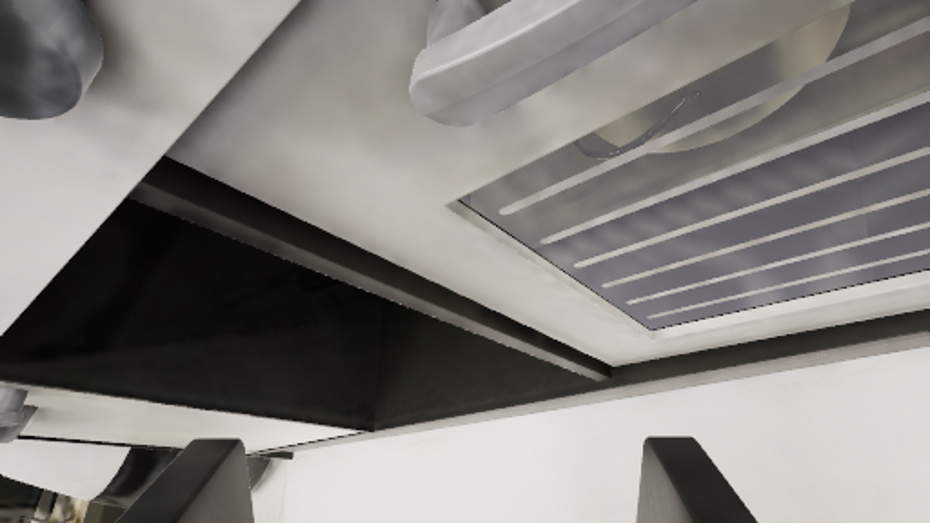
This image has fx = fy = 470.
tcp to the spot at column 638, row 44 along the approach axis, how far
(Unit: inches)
2.2 in from the fingertips.
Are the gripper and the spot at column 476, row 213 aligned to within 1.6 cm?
No.
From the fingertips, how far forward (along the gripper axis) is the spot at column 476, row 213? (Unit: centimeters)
Approx. 12.3 cm.
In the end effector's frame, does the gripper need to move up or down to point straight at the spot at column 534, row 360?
It's down.
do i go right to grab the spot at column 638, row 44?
Yes.
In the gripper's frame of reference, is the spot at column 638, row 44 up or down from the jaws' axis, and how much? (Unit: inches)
It's 3.1 in up in the gripper's frame.
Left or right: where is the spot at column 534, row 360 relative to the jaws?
From what I can see, right.
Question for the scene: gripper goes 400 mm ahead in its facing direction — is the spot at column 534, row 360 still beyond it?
No.
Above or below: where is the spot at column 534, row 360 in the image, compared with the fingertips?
In the image, the spot at column 534, row 360 is above the fingertips.
